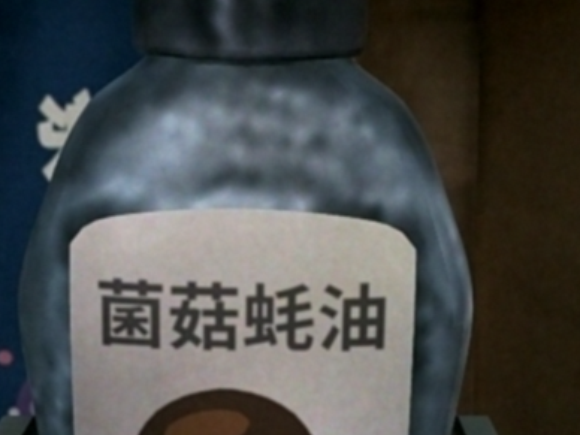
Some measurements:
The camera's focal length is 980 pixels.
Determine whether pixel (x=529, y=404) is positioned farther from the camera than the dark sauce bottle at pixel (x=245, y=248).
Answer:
yes
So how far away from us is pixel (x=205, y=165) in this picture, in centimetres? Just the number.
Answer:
12.9
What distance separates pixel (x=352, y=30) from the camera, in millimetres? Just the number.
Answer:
135
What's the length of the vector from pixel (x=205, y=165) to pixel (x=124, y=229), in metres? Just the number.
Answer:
0.014
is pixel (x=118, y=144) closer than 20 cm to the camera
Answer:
yes
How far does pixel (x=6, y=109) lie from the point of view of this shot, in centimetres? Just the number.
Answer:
17.8
